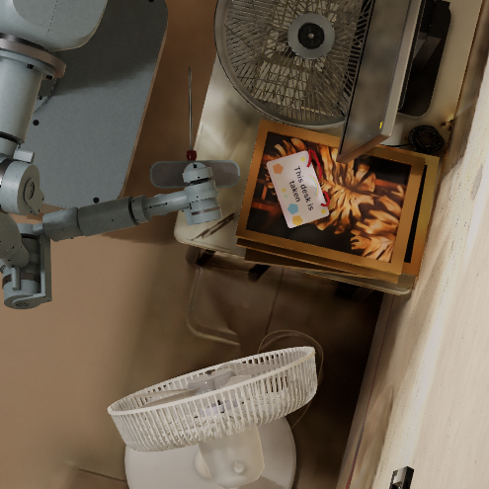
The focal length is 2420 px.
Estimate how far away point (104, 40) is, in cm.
495.3
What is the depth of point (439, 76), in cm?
465.5
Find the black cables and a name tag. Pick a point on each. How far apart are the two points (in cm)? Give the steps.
Black cables: at (425, 128), depth ≈ 461.0 cm
Name tag: at (299, 206), depth ≈ 449.9 cm
Offset across the image ≈ 28.0 cm
Depth offset = 461.0 − 449.9 = 11.1 cm
Distance = √(offset across the image² + depth offset²) = √(28.0² + 11.1²) = 30.1 cm
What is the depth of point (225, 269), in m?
5.249
